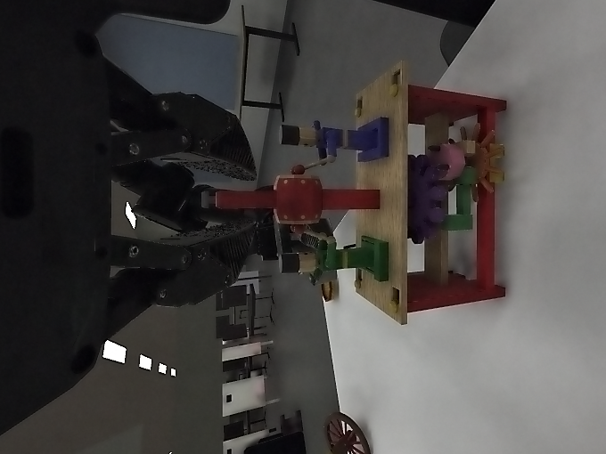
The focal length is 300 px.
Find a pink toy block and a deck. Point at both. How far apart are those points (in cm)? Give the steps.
Pink toy block: pixel (447, 167), depth ≈ 23.4 cm
Deck: pixel (376, 214), depth ≈ 25.4 cm
Offset across the image ≈ 6.4 cm
Depth offset = 25.4 − 23.4 = 2.0 cm
Total distance = √(offset across the image² + depth offset²) = √(6.4² + 2.0²) = 6.7 cm
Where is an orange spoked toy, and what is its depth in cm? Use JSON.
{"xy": [481, 172], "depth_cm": 24.3}
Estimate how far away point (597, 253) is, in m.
0.200
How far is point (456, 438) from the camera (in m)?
0.321
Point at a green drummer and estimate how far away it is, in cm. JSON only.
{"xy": [358, 260], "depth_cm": 24.1}
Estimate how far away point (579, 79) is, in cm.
21.0
